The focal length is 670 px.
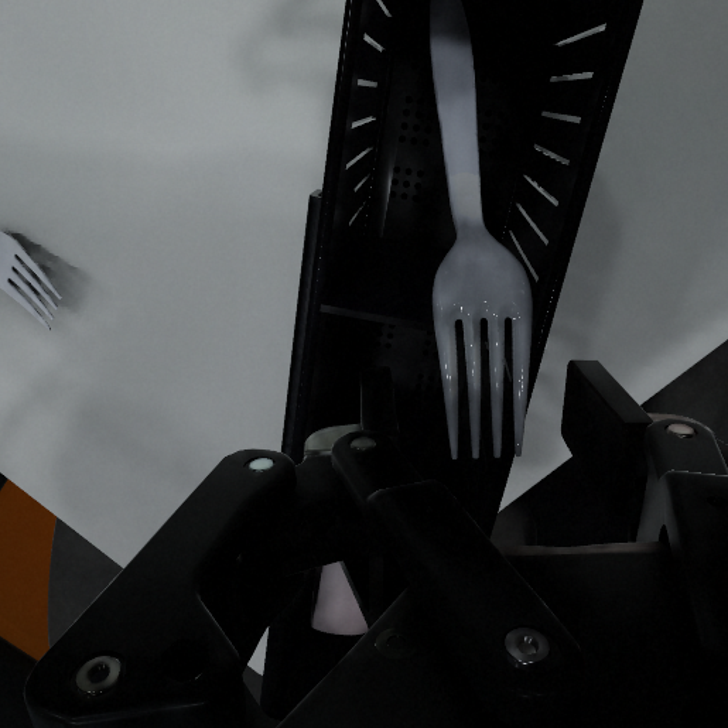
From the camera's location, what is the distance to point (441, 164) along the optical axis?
0.249m

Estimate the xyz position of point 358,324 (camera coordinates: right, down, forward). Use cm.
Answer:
(-0.2, -1.6, 27.5)

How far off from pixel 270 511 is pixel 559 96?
14.9cm

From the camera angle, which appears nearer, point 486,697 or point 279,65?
point 486,697

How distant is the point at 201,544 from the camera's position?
9.5cm

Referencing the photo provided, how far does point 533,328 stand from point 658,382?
14.0 cm

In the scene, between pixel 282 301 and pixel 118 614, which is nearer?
pixel 118 614

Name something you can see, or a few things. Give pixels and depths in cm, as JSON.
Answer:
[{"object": "white fork", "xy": [468, 269], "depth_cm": 17.2}]

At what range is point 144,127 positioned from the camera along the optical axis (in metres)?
0.275

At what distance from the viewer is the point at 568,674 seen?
6.7 centimetres

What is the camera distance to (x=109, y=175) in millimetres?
285

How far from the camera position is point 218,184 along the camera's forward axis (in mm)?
280

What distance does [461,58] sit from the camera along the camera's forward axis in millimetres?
211

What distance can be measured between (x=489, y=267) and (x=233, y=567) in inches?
4.13

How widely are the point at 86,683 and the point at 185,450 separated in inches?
10.39

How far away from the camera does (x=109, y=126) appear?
277 mm

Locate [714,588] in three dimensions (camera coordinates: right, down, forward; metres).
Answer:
(0.042, 0.027, 0.078)
